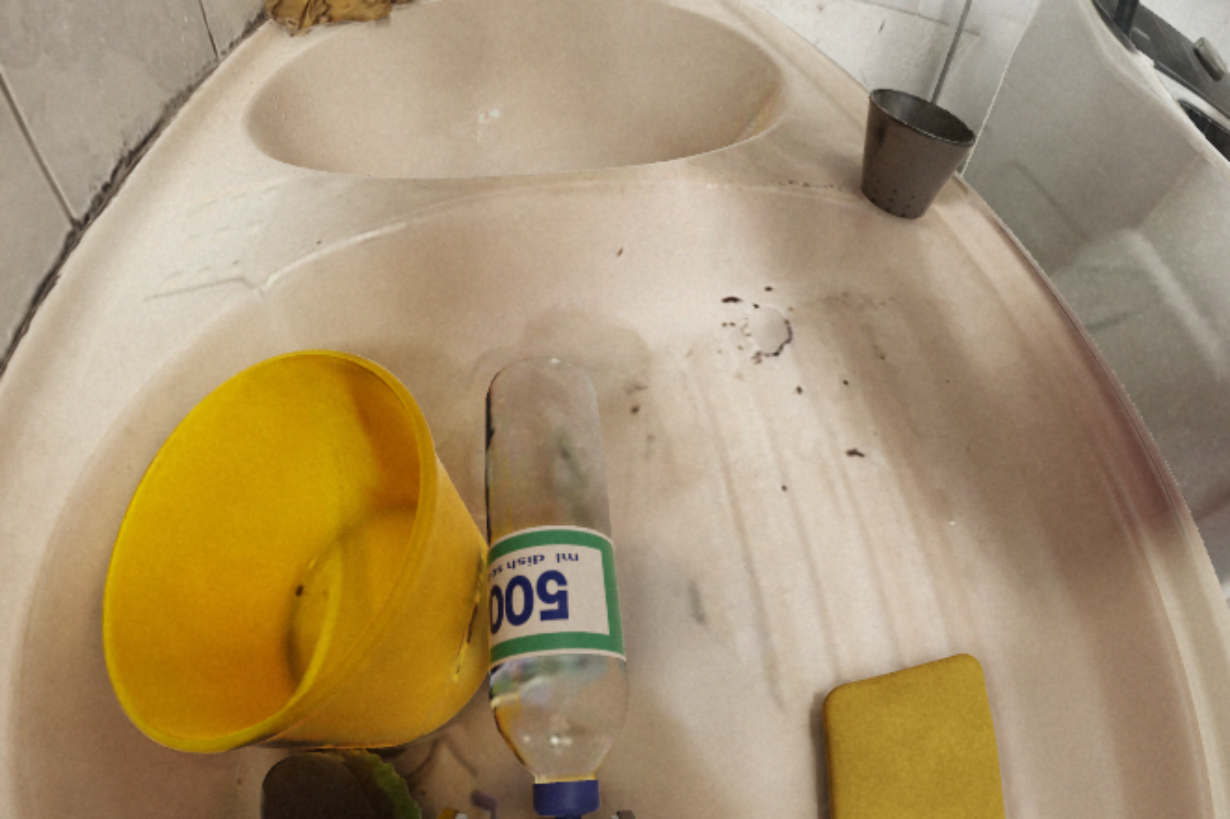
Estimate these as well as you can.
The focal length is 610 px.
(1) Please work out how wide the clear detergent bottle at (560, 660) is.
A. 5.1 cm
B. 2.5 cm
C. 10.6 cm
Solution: A. 5.1 cm
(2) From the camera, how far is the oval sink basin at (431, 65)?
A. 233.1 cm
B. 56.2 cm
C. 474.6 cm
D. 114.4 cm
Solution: B. 56.2 cm
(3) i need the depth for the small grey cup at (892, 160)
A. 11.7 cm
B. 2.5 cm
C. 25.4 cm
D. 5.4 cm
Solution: C. 25.4 cm
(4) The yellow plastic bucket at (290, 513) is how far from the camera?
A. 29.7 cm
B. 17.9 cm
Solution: A. 29.7 cm
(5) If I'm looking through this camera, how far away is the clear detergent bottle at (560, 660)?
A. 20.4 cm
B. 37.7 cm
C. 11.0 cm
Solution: A. 20.4 cm
